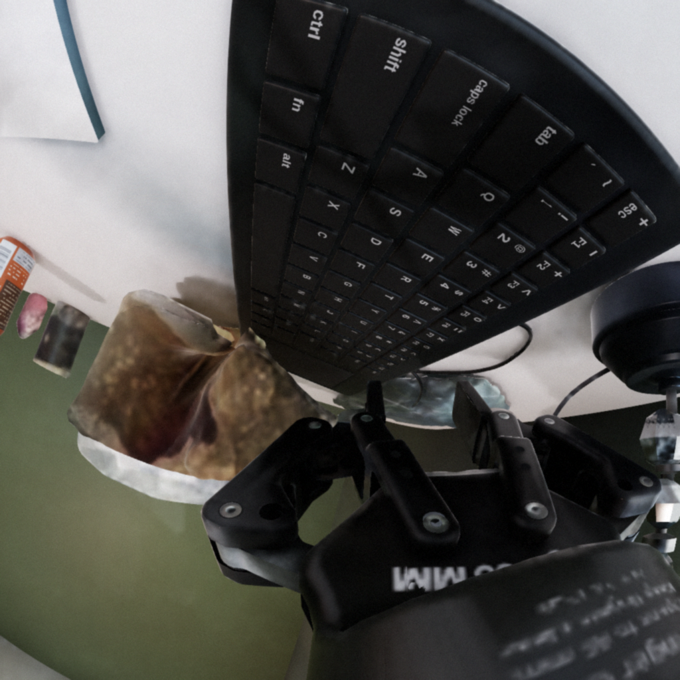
foreground pick, the thin black cable at [528, 342] vs the brown hollow container at [153, 362]	The thin black cable
depth at the dark tin at [66, 340]	49.4 cm
pixel [663, 313] z distance from camera	8.9 cm
camera range to pixel [417, 108]	6.4 cm
nearer the camera, pixel [653, 348] or pixel [143, 578]	Pixel [653, 348]
